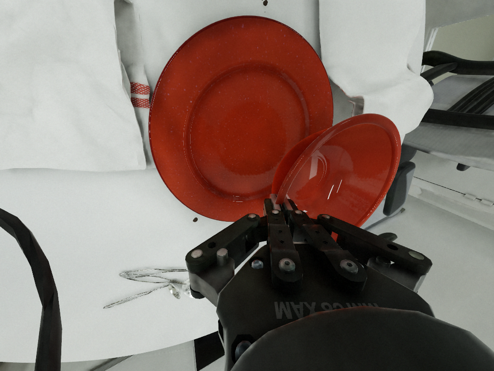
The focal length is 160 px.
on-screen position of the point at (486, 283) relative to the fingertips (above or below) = below
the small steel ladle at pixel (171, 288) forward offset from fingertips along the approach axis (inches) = 3
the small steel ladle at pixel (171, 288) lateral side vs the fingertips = left
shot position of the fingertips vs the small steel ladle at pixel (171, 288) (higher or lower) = higher
